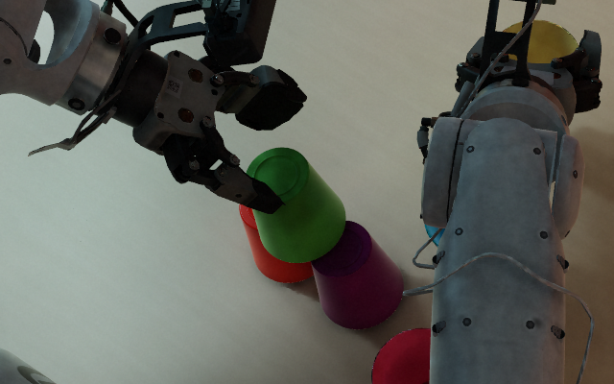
Is the distance from the camera to point (482, 41) smaller than the distance from the camera to point (519, 95)?
A) No B) Yes
A

What's the camera's distance to point (8, 326)?
A) 18.1 in B) 52.1 in C) 30.7 in
B

Is the camera more than 80 in away from point (237, 41)?
A) No B) Yes
A

dist point (8, 326) to the purple plastic cup at (371, 296)?
A) 27.6 in B) 54.5 in C) 7.1 in D) 14.0 in
D

